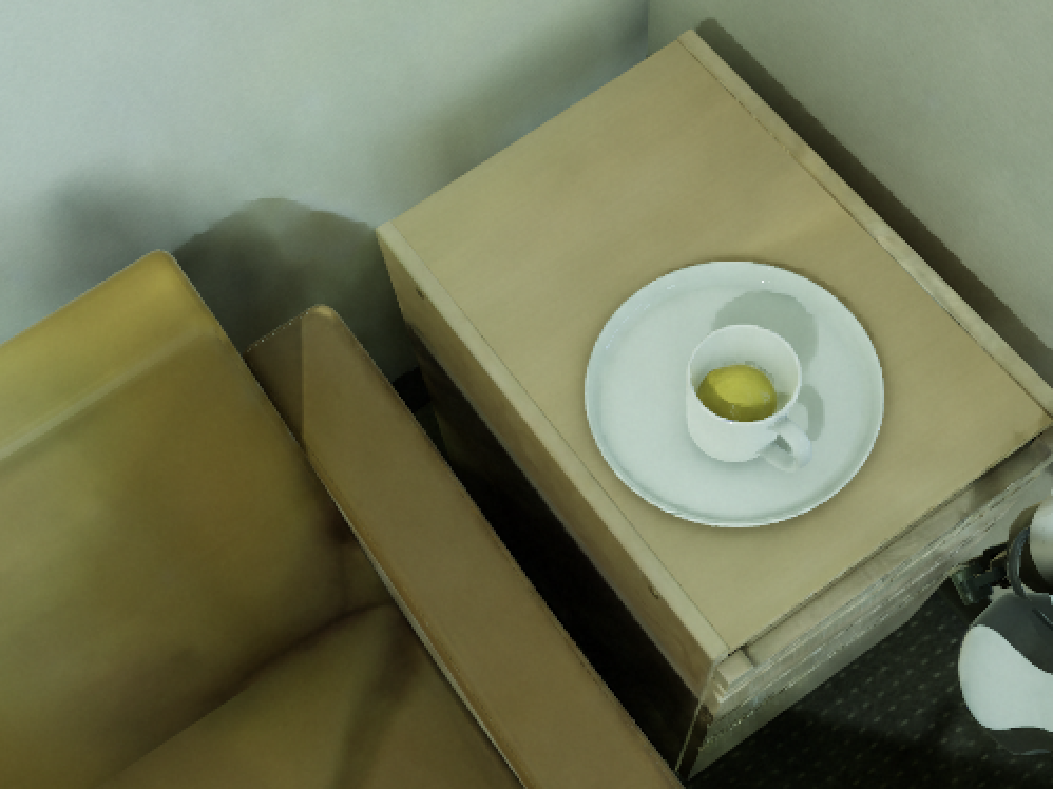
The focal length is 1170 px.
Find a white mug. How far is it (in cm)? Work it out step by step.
Location: (769, 361)
Opposite edges: (749, 324), (749, 459)
Size in pixels = 459 − 324 = 135 px
Actual size ≈ 11.6 cm
Depth = focal length × actual size / size in pixels = 1170 × 11.6 / 135 = 100.5 cm
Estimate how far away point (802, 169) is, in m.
1.139
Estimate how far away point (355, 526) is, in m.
1.117
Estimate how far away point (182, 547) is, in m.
1.122
